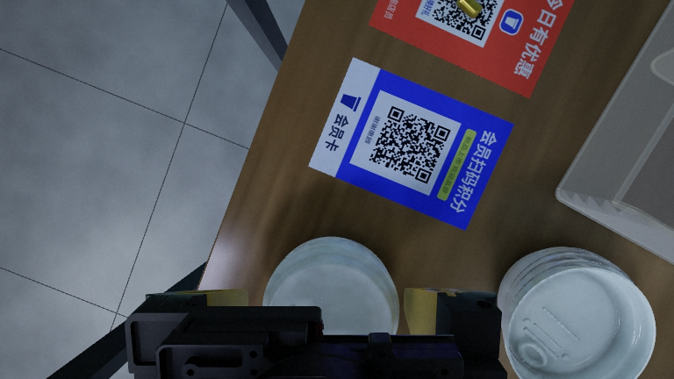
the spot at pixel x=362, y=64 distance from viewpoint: 23.0 cm
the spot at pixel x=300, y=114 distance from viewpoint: 23.4 cm
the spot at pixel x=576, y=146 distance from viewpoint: 23.2 cm
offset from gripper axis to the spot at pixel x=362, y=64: 2.3 cm to the right, 14.8 cm up
